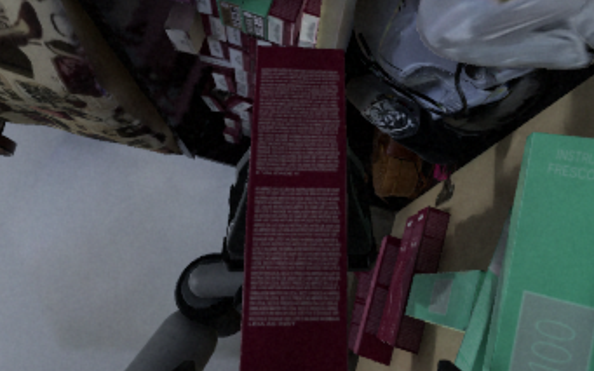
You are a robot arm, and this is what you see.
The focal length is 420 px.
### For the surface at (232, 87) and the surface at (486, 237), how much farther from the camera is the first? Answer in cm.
Depth difference is 24.2 centimeters.

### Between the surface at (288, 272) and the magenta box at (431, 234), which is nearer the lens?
The surface at (288, 272) is nearer.

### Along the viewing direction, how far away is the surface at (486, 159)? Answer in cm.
45.3 centimeters, roughly.

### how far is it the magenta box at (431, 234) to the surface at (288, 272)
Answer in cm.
About 36.0 centimeters, straight-line.

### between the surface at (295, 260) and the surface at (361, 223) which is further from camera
The surface at (361, 223) is deeper.

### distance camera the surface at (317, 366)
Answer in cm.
I'd say 18.6 centimeters.

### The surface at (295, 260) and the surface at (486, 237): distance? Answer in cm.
About 27.3 centimeters apart.

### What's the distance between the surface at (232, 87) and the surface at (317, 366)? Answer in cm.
That's roughly 51.8 centimeters.

